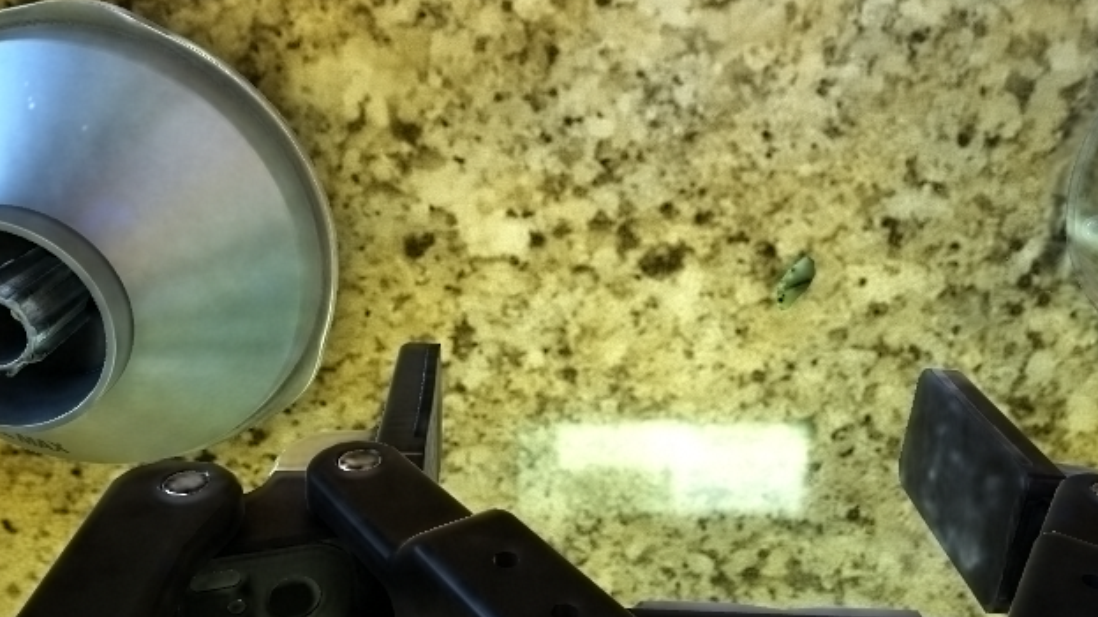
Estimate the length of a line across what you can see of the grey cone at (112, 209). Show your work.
Physical size ≈ 12.8 cm
Opposite edges: (112, 5), (112, 463)
Size in pixels = 463 - 5 = 458 px
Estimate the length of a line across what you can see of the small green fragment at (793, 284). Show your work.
Physical size ≈ 1.7 cm
Opposite edges: (777, 301), (814, 264)
Size in pixels = sqrt((814 - 777)^2 + (301 - 264)^2) = 52 px
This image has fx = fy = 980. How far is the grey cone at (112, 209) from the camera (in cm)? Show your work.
Distance from the camera = focal length * physical size / size in pixels = 980 * 12.8 / 458 = 27.4 cm
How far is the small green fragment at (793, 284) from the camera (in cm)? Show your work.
Distance from the camera = focal length * physical size / size in pixels = 980 * 1.7 / 52 = 32.0 cm
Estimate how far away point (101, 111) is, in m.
0.245
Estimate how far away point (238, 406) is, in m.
0.285
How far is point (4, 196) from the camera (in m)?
0.231
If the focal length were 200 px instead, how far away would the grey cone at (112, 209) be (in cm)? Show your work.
Distance from the camera = focal length * physical size / size in pixels = 200 * 12.8 / 458 = 5.6 cm
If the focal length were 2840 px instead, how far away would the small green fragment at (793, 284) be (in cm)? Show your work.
Distance from the camera = focal length * physical size / size in pixels = 2840 * 1.7 / 52 = 92.8 cm
